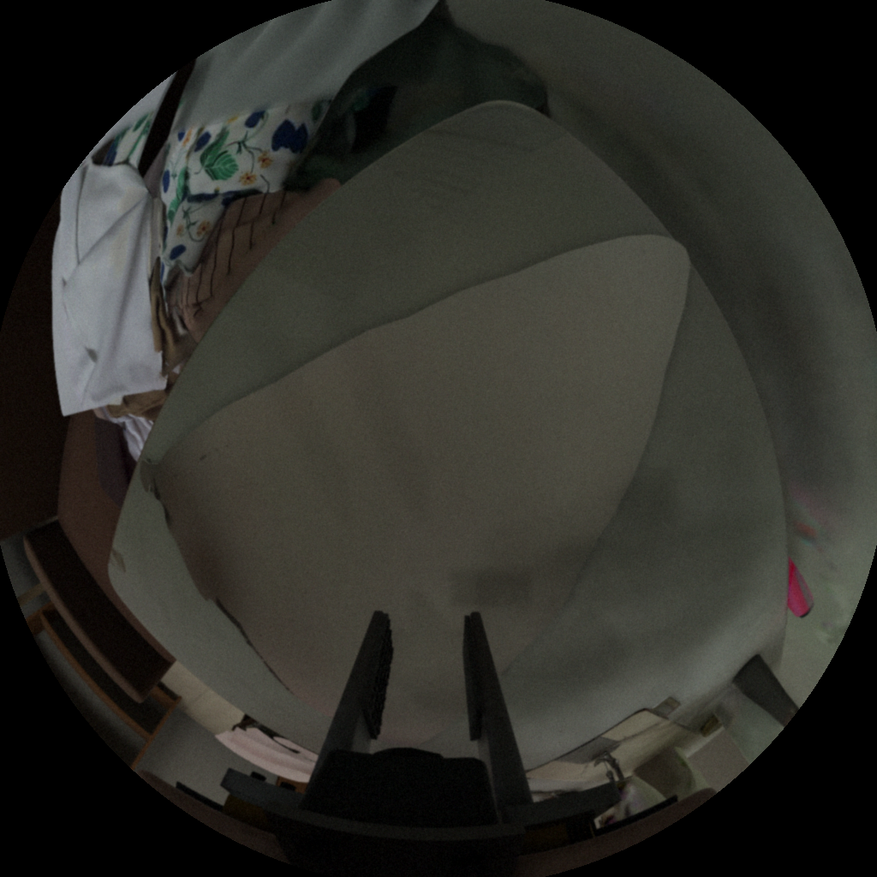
wrist cam: the cloth at (263,146) above or below the jaws' center line, how far
(in mm) Say it as you would aloud. up: three hundred sixty-three millimetres
Can you tell me the distance from the gripper's fingers to pixel (203,664) (mm)? Say it as you would aloud. two hundred fifty-one millimetres
Along the gripper's forward direction, how far do the fingertips have left to the cloth at (263,146) (mm)? Say it as you would aloud. one hundred four millimetres
How far is pixel (534,670) beyond where the jaws currently end, along the gripper axis (mm)? Say it as you would aloud. forty-six millimetres
Gripper needs to face pixel (534,670). What's the shift across and up/down (mm)? Say it as you would aloud. right: seventy-five millimetres, then down: ninety millimetres
